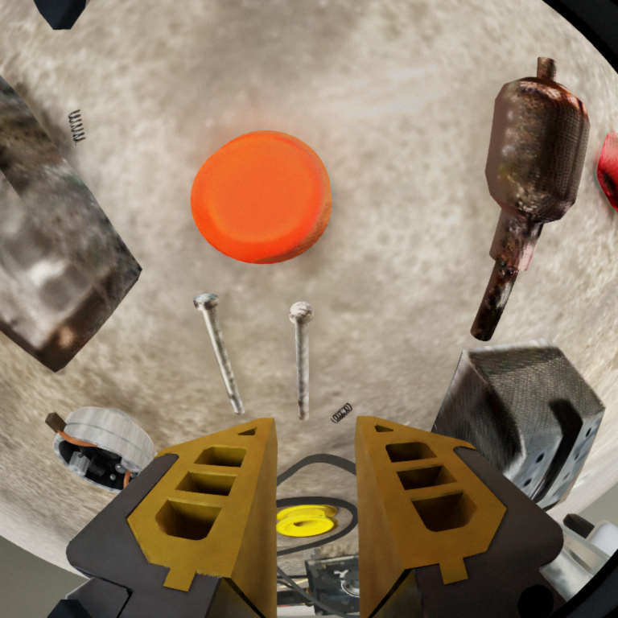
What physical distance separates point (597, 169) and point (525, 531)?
163mm

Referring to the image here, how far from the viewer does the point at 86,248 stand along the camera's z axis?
0.068 metres

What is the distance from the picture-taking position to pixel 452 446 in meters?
0.062

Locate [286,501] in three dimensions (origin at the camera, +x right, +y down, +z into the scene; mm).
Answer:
(-16, 142, 197)

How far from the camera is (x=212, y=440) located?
0.232 ft

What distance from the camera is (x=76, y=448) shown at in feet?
0.398

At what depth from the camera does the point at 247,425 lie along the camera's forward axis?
0.267 feet

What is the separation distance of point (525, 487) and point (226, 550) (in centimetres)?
13.5

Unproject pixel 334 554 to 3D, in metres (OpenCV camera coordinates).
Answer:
(0.030, 0.290, 0.283)

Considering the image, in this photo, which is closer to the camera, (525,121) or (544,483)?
(525,121)

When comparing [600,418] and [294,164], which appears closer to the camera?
[294,164]

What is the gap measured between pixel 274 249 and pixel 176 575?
0.080 meters

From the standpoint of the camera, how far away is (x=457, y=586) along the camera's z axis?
0.98 inches

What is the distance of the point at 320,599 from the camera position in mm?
254

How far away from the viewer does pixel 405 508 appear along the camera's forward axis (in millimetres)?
42

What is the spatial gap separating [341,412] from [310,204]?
105 mm

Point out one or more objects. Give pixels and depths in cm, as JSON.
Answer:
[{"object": "orange bottle cap", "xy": [239, 216], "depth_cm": 7.8}, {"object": "dark grey cable", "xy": [331, 459], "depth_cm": 14.9}, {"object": "motor end cap", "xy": [94, 432], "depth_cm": 10.4}, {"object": "motor armature", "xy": [549, 159], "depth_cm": 6.3}, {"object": "long metal fastener", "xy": [304, 314], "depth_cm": 10.7}]

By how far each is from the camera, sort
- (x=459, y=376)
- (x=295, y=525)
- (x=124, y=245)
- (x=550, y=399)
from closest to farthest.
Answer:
(x=124, y=245) → (x=550, y=399) → (x=459, y=376) → (x=295, y=525)
